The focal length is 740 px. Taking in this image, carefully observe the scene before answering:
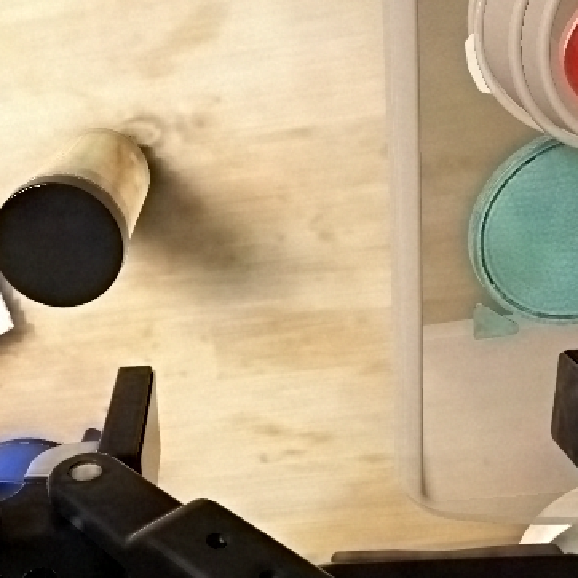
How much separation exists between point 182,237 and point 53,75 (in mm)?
101

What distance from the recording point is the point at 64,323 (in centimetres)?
39.3

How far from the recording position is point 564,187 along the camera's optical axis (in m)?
0.370

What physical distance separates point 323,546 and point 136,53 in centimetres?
31.4

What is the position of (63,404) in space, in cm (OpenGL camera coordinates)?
(-13.1, -6.7, -41.3)

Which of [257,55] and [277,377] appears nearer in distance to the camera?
[257,55]

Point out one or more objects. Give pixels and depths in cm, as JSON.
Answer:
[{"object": "teal lid", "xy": [561, 216], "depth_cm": 37.6}]

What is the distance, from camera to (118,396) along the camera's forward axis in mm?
137

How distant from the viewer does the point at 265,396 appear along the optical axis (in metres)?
0.419

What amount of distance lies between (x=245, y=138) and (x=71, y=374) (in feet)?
0.542

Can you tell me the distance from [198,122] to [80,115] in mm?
57

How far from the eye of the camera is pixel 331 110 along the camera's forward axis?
35.7 centimetres

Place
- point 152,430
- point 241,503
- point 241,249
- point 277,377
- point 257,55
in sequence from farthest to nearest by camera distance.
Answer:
point 241,503
point 277,377
point 241,249
point 257,55
point 152,430

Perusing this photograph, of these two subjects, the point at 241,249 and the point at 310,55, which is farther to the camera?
the point at 241,249

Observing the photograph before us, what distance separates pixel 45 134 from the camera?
0.351 meters

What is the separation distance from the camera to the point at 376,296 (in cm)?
39.8

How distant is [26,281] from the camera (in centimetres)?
27.0

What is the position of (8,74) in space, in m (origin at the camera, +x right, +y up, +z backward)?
(-0.133, 0.102, -0.338)
